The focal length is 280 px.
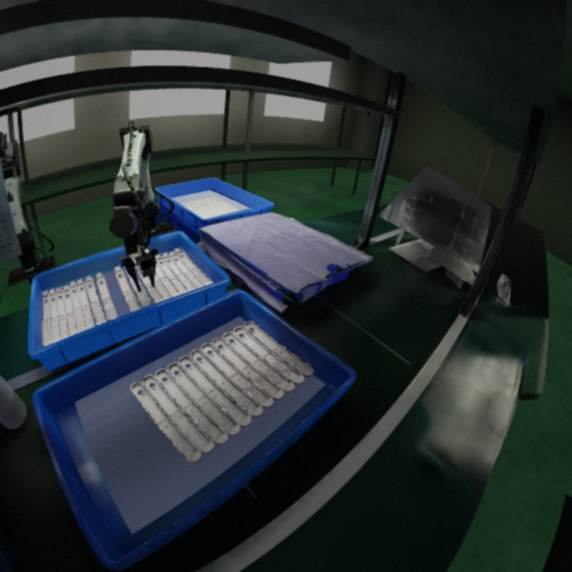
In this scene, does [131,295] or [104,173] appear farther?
[104,173]

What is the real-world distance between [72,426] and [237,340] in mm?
429

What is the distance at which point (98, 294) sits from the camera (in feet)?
2.37

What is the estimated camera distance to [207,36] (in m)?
0.45

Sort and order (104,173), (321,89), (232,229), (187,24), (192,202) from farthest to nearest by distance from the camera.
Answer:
(104,173) → (192,202) → (232,229) → (321,89) → (187,24)

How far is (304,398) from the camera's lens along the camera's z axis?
549mm

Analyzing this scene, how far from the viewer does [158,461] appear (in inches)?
15.40

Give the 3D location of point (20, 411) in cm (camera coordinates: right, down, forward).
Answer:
(-54.8, 26.0, 35.8)

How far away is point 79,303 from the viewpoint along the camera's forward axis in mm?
666

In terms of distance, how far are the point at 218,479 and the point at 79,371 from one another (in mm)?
335

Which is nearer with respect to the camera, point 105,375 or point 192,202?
point 105,375

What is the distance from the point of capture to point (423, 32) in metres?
0.35

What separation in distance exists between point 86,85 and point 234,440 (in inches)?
25.83

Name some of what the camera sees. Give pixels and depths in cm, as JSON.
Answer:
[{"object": "liner sheet", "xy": [141, 484], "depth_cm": 34.9}, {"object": "blue tray", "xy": [64, 275], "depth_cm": 71.3}, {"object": "long narrow strip", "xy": [274, 344], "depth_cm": 66.3}]

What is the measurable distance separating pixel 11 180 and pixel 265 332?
3.163 feet

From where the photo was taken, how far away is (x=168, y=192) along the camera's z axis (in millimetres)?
1375

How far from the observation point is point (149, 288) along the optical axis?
77.5cm

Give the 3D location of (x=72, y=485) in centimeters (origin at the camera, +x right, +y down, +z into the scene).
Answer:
(-33.7, 31.4, 27.4)
